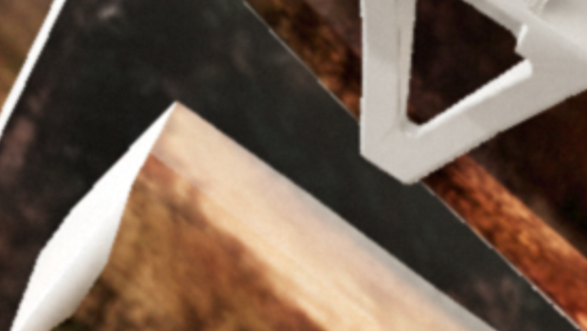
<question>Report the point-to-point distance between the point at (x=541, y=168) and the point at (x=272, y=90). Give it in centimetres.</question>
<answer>about 19.4 cm</answer>
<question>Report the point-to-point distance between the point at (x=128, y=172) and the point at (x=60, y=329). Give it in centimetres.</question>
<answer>about 6.1 cm</answer>
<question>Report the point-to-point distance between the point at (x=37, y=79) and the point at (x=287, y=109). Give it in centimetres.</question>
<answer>about 8.7 cm</answer>
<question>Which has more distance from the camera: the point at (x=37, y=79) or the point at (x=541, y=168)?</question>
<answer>the point at (x=37, y=79)</answer>
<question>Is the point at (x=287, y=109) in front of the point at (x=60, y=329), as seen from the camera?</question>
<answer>no</answer>
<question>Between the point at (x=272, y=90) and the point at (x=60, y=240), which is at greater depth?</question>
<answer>the point at (x=272, y=90)</answer>
